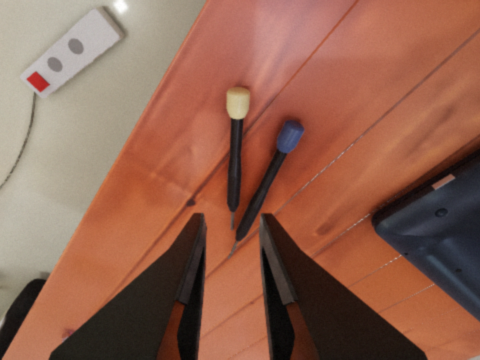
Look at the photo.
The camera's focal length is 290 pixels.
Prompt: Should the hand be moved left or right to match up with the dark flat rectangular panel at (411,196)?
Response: I'm going with right.

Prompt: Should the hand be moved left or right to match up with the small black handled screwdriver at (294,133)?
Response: I'm going with right.

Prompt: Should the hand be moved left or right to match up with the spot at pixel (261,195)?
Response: I'm going with right.

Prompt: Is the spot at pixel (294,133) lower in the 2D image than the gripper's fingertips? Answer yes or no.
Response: No.

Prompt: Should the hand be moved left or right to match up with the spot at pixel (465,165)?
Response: I'm going with right.

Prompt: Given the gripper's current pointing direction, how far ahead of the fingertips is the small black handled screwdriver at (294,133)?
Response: Looks like 5.7cm.

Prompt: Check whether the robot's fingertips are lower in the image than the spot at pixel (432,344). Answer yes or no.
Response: No.

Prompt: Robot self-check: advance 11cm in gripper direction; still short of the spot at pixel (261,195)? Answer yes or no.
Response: no

